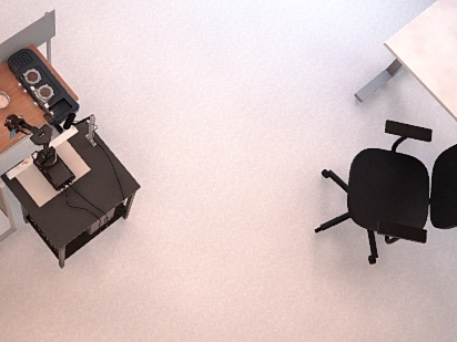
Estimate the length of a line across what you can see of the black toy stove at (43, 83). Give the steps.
Physical size ≈ 16.7 cm
Opposite edges: (30, 95), (54, 75)
Apparent size = √((54 − 30)² + (95 − 75)²) = 31 px
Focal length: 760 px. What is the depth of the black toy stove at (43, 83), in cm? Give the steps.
Distance from the camera = focal length × physical size / apparent size = 760 × 16.7 / 31 = 409.4 cm
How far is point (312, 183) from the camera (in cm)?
478.0
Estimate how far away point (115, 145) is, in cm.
469.5
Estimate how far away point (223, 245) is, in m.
4.57
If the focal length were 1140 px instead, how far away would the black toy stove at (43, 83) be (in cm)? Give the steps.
Distance from the camera = focal length × physical size / apparent size = 1140 × 16.7 / 31 = 614.1 cm
